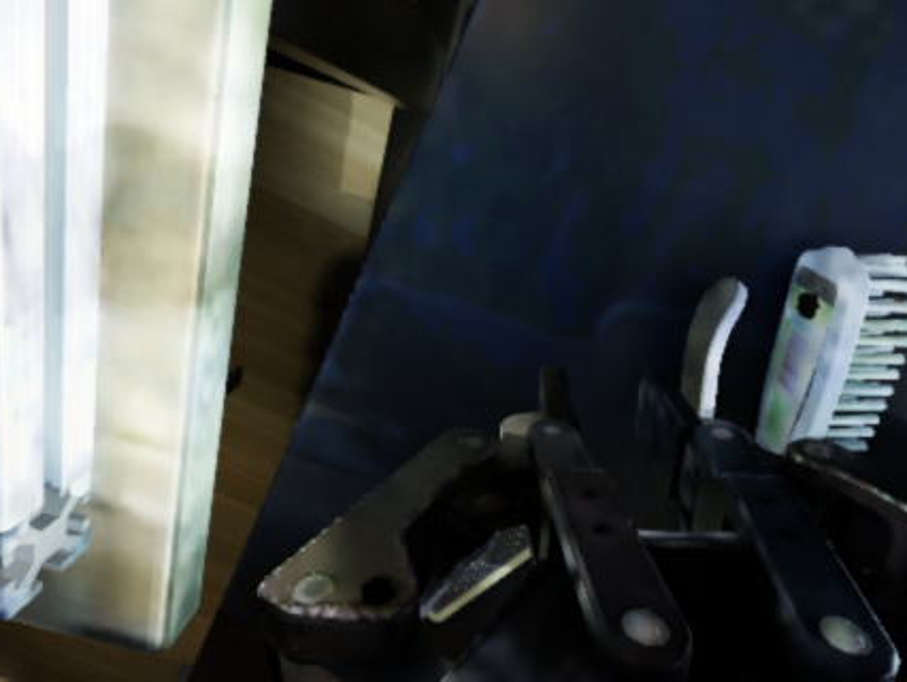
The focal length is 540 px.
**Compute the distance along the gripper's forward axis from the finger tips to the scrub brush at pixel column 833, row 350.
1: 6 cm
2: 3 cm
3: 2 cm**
3

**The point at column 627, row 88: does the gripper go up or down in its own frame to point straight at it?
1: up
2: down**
1

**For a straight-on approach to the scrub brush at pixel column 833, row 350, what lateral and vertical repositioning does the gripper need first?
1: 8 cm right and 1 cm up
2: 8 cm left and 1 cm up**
1

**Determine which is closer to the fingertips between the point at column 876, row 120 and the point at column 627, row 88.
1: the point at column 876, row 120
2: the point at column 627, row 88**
2

